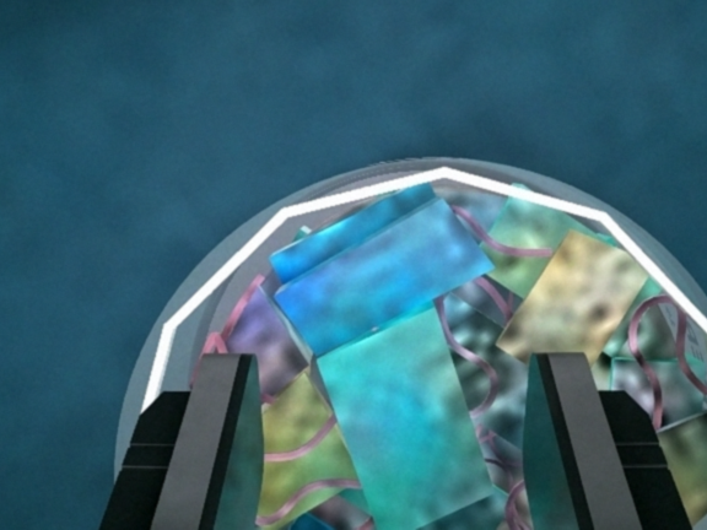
**Need the farther of the turquoise block @ (401, 452) and the point at (533, 447) from the camera.**
turquoise block @ (401, 452)

**Any idea how far the point at (600, 374) is from the turquoise block @ (401, 452)? (Unit: m) No need to be exact. Leave out the unit.**
0.04

**Where along the depth axis is the point at (206, 445), counting from the camera? (Unit: m) No need to be exact. Leave out the unit.**
0.12

**Is the point at (144, 493) further away from the camera than the point at (645, 393)? True or false?**
False

**I'd like the distance from the camera to the point at (600, 374). (Unit: m) No need to be exact. Leave out the unit.**
0.18

**Measure the straight-line distance from the point at (206, 445) to the point at (144, 493). (Unit: m) No need to be exact. Leave out the unit.**
0.01

**Tell me how far into the scene the point at (629, 410) sits, measured from the camera. (Unit: m) No need to be exact. Leave out the unit.**
0.13

